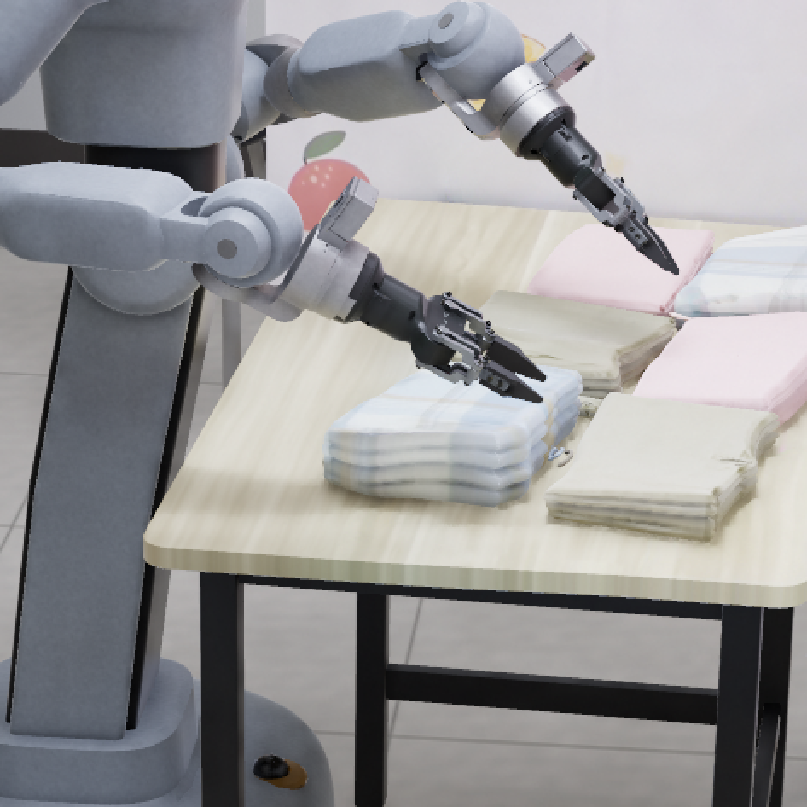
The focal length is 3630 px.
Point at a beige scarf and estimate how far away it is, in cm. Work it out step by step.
Position in the image: (674, 449)
Edges: (575, 455), (757, 479)
Span in the image = √((757 - 575)² + (479 - 455)²) = 184 px
Physical span ≈ 17.2 cm
Depth = focal length × physical span / span in the image = 3630 × 17.2 / 184 = 339.3 cm
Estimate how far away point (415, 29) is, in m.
3.668
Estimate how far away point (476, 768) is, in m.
4.505
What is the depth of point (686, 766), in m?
4.526
